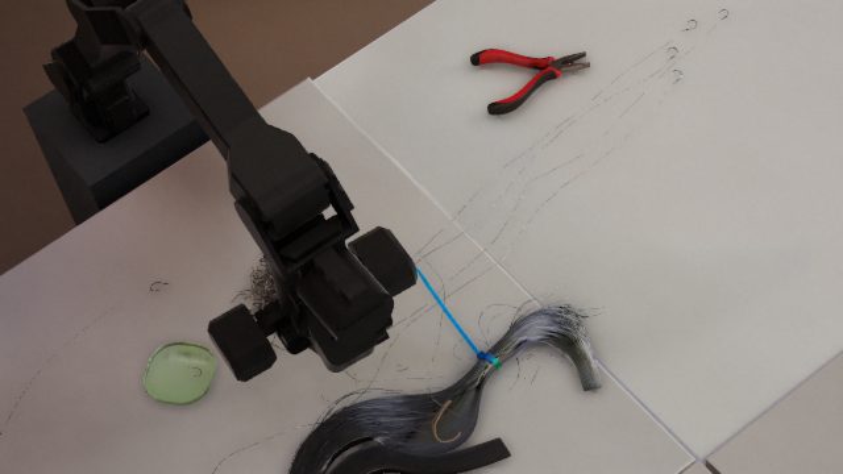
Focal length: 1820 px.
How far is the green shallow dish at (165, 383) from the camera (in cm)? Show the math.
Real size ≈ 6.7 cm
Opposite edges: (146, 368), (213, 378)
Size in pixels = sqrt((213 - 146)^2 + (378 - 368)^2) = 68 px
Distance from the camera = focal length * real size / size in pixels = 1820 * 6.7 / 68 = 179.3 cm
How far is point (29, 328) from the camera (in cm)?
177.3
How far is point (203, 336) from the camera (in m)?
1.746
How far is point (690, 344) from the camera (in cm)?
169.0
